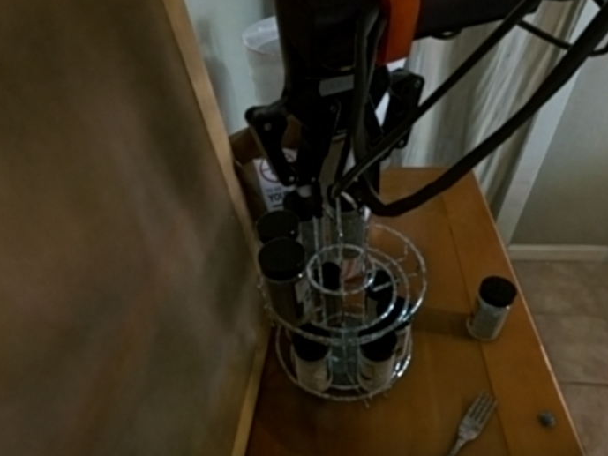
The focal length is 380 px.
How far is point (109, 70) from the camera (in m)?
0.232
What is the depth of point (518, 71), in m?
1.131
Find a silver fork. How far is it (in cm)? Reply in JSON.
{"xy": [468, 426], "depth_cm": 45.0}
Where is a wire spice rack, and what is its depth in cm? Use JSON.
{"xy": [346, 376], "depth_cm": 49.8}
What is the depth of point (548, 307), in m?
1.633
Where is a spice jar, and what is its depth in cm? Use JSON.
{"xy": [279, 279], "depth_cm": 33.8}
